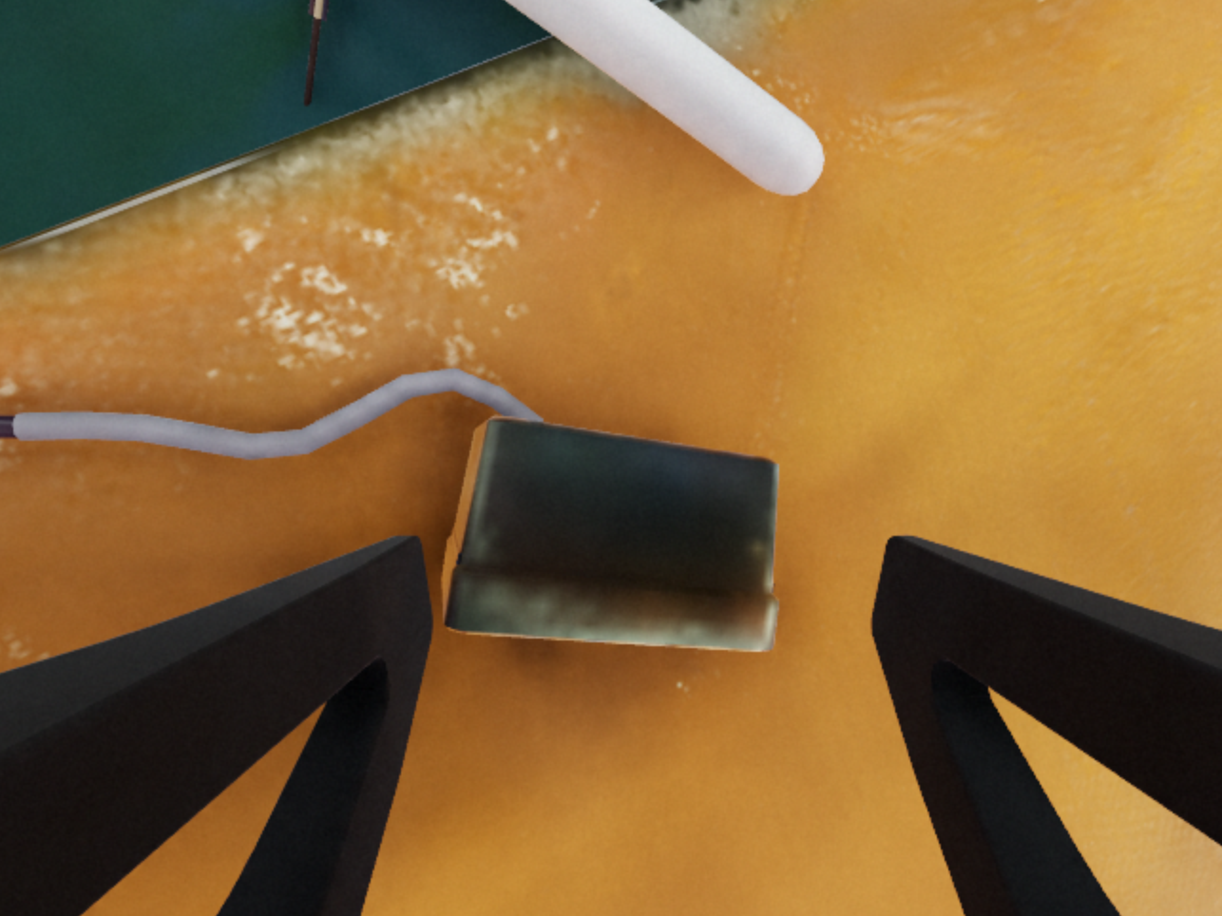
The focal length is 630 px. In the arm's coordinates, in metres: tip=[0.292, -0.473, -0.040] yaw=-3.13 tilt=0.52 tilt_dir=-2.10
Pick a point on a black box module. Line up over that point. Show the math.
Black box module: pixel (565, 502)
Where the gripper would land: (613, 557)
Gap right in the image ≈ -0.008 m
Gap up in the image ≈ 0.008 m
Image right, in the arm's axes = (cos(yaw), sin(yaw)) = (cos(-3.13), sin(-3.13)) = (-1.000, -0.012)
Image up, in the arm's axes = (-sin(yaw), cos(yaw)) = (0.012, -1.000)
Move = gap right * image right + gap up * image up = -0.008 * (-1.000, -0.012) + 0.008 * (0.012, -1.000) = (0.008, -0.008) m
Goal = tip + move = (0.292, -0.473) + (0.008, -0.008) = (0.300, -0.481) m
Length of the move = sqrt(0.008^2 + (-0.008)^2) = 0.011 m
Lined up before moving (within 0.02 m)? 0.011 < 0.02, so yes
